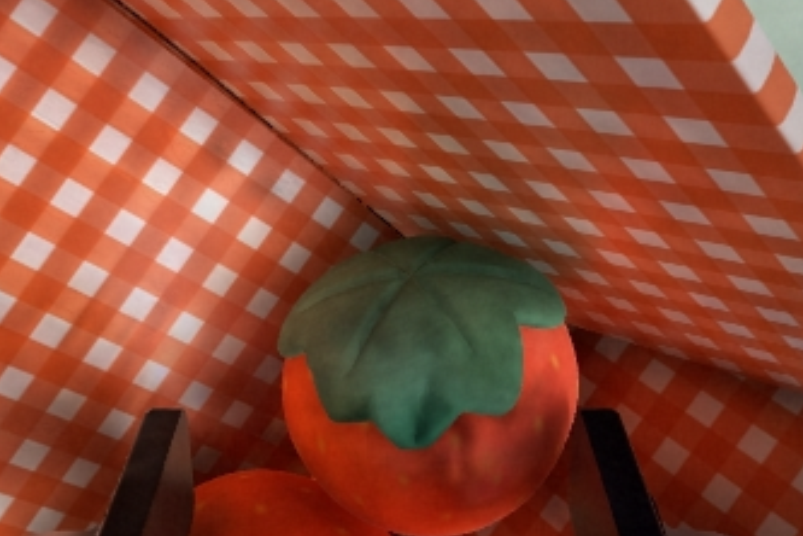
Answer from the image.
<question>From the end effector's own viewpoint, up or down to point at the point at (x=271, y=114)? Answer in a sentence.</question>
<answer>It's up.</answer>
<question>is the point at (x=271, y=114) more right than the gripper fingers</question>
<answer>No</answer>
